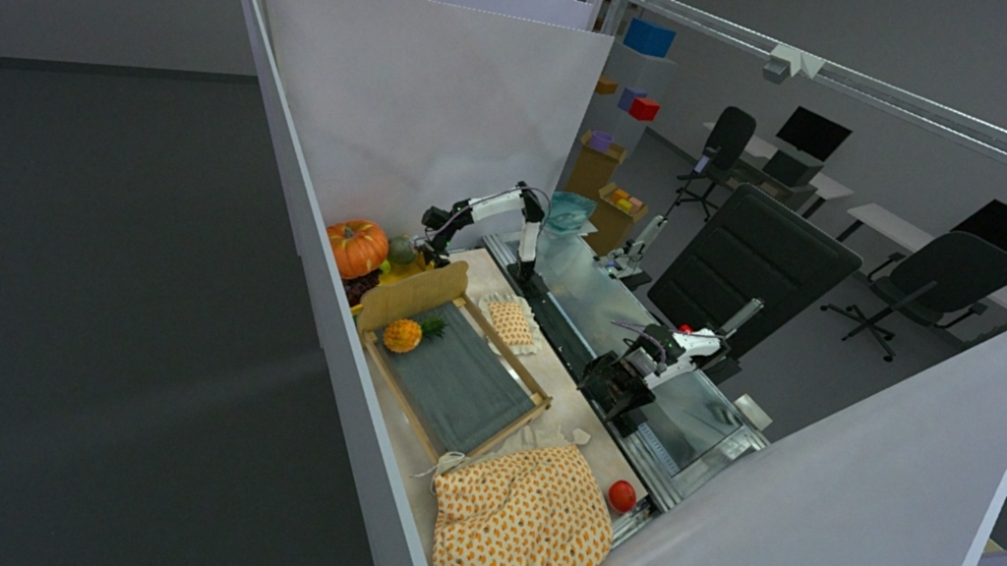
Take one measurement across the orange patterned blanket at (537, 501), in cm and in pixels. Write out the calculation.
Actual size ≈ 42.8 cm
Endpoints: (435, 527), (598, 486)
Size in pixels = √((598 − 435)² + (527 − 486)²) = 168 px
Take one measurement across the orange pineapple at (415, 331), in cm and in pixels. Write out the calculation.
Actual size ≈ 19.8 cm
Endpoints: (384, 342), (444, 322)
Size in pixels = √((444 − 384)² + (342 − 322)²) = 63 px
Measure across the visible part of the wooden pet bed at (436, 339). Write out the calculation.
Actual size ≈ 52.6 cm
Endpoints: (401, 280), (498, 441)
Size in pixels = √((498 − 401)² + (441 − 280)²) = 188 px
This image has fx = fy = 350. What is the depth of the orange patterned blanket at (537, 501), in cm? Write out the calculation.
Depth = focal length × actual size / size in pixels = 350 × 42.8 / 168 = 89.2 cm
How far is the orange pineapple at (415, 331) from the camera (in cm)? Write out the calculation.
Depth = focal length × actual size / size in pixels = 350 × 19.8 / 63 = 110.0 cm
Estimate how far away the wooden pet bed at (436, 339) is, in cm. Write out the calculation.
Depth = focal length × actual size / size in pixels = 350 × 52.6 / 188 = 97.9 cm
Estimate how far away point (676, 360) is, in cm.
87.5
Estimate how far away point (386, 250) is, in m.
1.25
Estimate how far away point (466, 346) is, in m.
1.15
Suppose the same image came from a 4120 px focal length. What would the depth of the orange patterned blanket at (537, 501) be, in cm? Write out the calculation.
Depth = focal length × actual size / size in pixels = 4120 × 42.8 / 168 = 1049.6 cm
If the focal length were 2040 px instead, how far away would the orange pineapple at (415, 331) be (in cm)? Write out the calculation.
Depth = focal length × actual size / size in pixels = 2040 × 19.8 / 63 = 641.1 cm
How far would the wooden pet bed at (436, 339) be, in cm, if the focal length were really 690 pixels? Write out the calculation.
Depth = focal length × actual size / size in pixels = 690 × 52.6 / 188 = 193.1 cm
